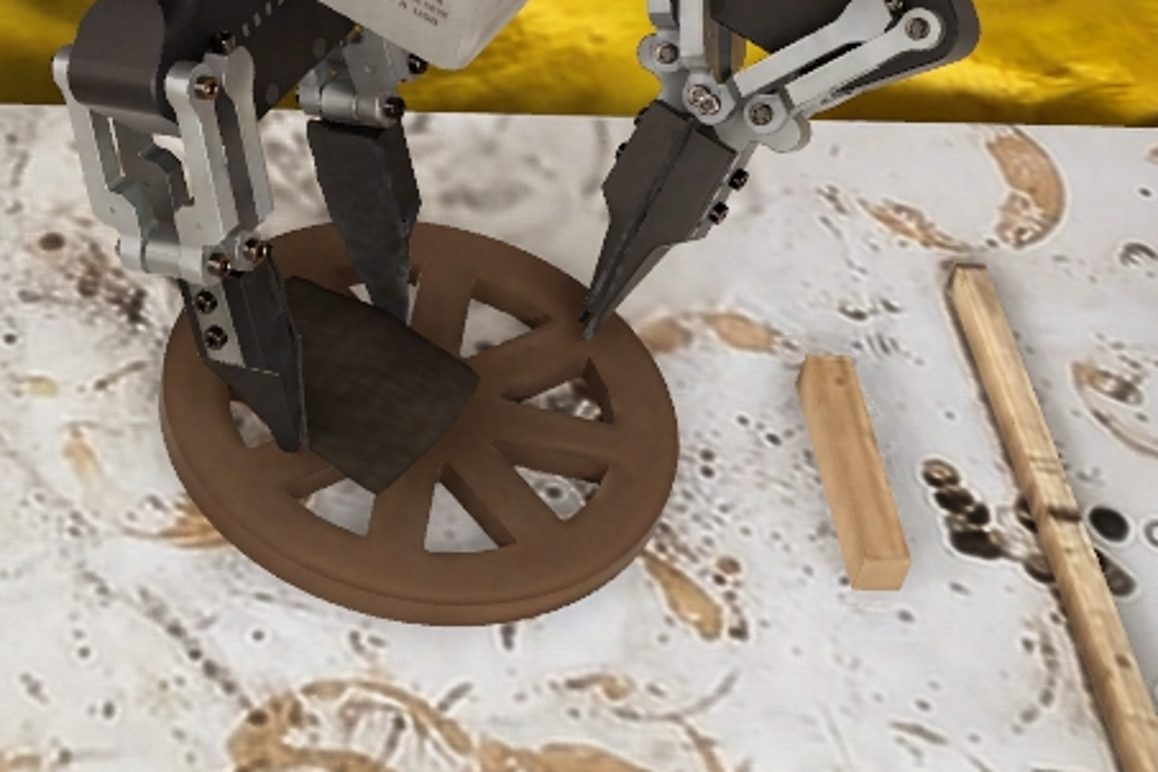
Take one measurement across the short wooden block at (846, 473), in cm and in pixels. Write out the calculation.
Physical size ≈ 1.6 cm
Edges: (823, 480), (884, 464)
Size in pixels = √((884 - 823)² + (480 - 464)²) = 63 px
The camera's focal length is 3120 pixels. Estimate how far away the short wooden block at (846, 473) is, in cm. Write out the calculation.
Distance from the camera = focal length × physical size / size in pixels = 3120 × 1.6 / 63 = 79.2 cm
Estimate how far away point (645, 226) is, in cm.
78.1
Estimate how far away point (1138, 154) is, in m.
0.902
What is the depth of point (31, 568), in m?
0.727
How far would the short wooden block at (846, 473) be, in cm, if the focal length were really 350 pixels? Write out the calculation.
Distance from the camera = focal length × physical size / size in pixels = 350 × 1.6 / 63 = 8.9 cm
